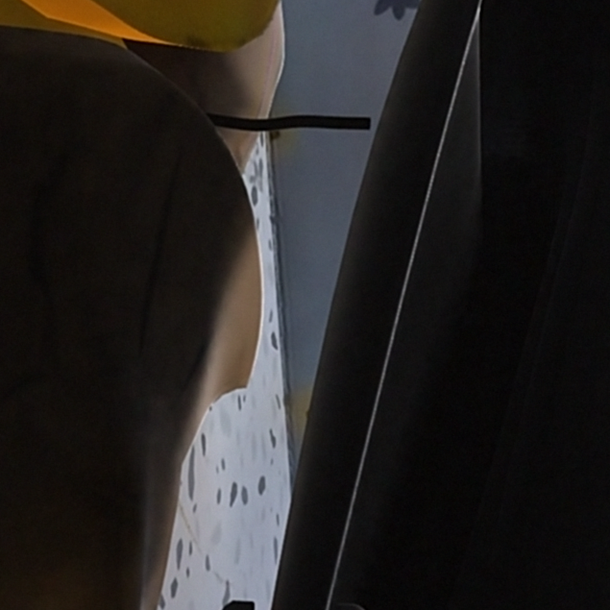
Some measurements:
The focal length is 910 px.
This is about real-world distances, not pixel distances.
[request] What's the straight distance from the point at (520,348) over to the point at (410,218)? Use a full sentence.
[reply] The point at (520,348) and the point at (410,218) are 11.9 cm apart.
[request] depth of the point at (109,531)
Use a full sentence.
[reply] The estimated depth of the point at (109,531) from the camera is 22.8 cm.
[request] I need to know: is the point at (520,348) nearer the camera than the point at (198,307) is? Return a boolean.
[reply] true
[request] The point at (48,357) is how far from the camera? Use a full sentence.
[reply] The point at (48,357) lies at roughly 22.3 cm from the camera.
[request] Give the depth of the point at (1,291) relative to the camera. Use a full sentence.
[reply] The z-distance from the camera to the point at (1,291) is 20.8 cm.
